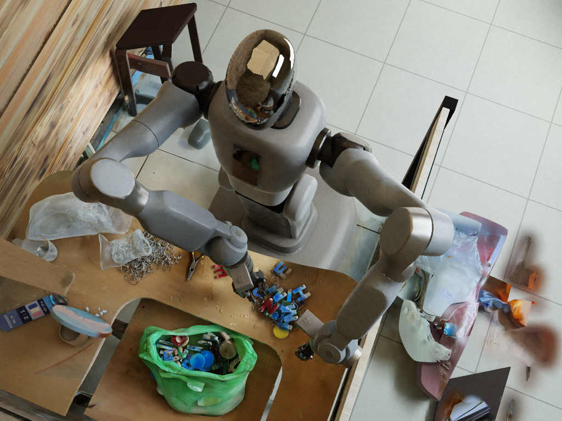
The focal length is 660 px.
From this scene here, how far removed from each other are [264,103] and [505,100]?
2.039 metres

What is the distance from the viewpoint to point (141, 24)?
2.451 meters

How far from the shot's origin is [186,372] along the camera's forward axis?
71.12 inches

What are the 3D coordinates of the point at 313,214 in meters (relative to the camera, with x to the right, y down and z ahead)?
(0.122, 0.013, 2.455)

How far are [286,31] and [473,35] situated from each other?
0.889m

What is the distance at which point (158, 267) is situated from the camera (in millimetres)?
1961

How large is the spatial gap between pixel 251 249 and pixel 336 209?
36.6 centimetres

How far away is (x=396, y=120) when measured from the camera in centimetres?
297.4

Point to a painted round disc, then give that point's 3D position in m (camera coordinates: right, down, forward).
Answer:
[82, 317], at (-0.552, 0.299, 1.837)

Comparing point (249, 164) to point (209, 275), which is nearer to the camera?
point (249, 164)

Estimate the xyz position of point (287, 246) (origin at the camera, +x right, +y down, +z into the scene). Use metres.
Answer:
(0.023, 0.131, 2.410)

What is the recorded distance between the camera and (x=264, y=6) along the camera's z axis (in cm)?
316.7

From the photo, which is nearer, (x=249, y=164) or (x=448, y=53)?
(x=249, y=164)

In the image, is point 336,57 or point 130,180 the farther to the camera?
point 336,57

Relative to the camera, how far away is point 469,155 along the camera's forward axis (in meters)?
2.923

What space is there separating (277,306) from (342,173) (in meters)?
0.568

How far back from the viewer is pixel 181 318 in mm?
1973

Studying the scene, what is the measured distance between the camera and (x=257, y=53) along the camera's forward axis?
1.261 m
